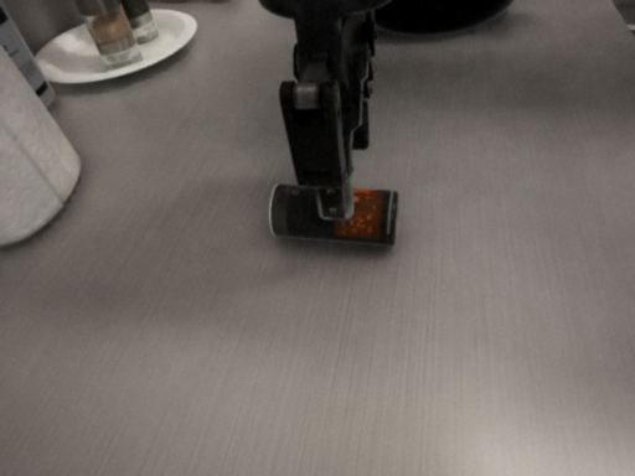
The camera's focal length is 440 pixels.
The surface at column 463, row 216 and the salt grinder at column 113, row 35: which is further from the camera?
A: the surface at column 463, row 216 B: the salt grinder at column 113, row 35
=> B
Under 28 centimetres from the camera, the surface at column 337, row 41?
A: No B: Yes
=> B
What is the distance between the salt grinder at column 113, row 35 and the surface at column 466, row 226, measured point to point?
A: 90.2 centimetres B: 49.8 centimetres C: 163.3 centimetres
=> B
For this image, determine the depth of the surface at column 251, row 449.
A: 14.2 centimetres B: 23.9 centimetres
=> B
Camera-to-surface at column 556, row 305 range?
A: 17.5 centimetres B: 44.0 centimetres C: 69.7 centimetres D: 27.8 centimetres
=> D
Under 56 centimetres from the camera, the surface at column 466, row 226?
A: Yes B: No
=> A
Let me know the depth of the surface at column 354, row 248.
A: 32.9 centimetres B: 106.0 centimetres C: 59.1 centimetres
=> A
